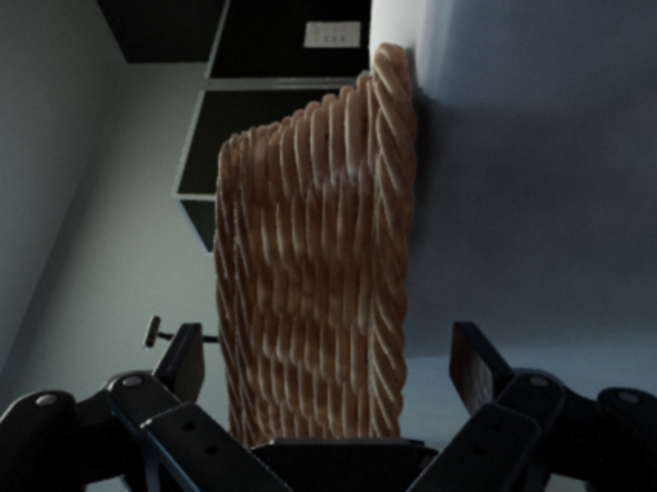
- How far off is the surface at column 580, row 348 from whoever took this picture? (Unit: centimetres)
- 25.0 centimetres
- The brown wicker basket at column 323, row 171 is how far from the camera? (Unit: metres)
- 0.138 metres
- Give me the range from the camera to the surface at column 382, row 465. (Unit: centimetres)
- 9.1 centimetres
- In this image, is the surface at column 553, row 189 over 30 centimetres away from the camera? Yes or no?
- No
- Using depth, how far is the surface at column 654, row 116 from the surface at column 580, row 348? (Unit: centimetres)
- 17.0 centimetres
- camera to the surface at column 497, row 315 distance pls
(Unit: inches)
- 9.0 inches
